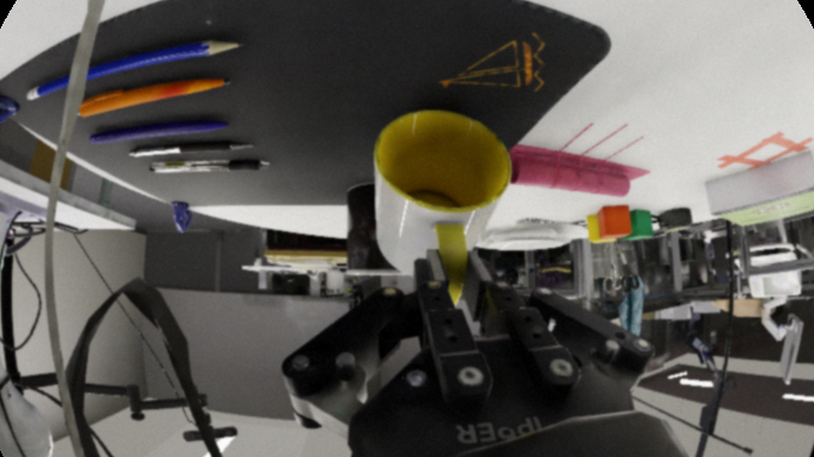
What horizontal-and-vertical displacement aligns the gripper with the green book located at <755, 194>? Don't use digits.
right by four hundred twenty millimetres / up by forty-nine millimetres
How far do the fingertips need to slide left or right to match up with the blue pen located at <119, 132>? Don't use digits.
left by two hundred forty-five millimetres
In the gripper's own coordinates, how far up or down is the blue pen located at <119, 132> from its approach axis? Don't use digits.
up by ninety-four millimetres
